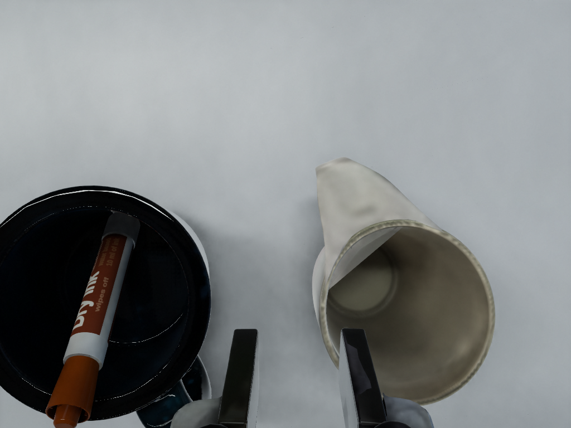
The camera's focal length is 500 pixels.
From the lens, the spot at pixel (x=66, y=269) is about 29.4 cm away.
In this image, the depth of the spot at pixel (x=460, y=280) is roughly 24.9 cm.
The camera is separated from the spot at pixel (x=467, y=223) by 33.6 cm.
Measured from the camera, the spot at pixel (x=213, y=171) is 31.7 cm away.
Out of the spot at pixel (x=396, y=218) and the spot at pixel (x=429, y=172), the one further from the camera is the spot at pixel (x=429, y=172).
The distance between the lens and the spot at pixel (x=243, y=224) is 31.9 cm.
The distance separating the spot at pixel (x=467, y=223) and the spot at pixel (x=429, y=172) is roughly 4.4 cm.
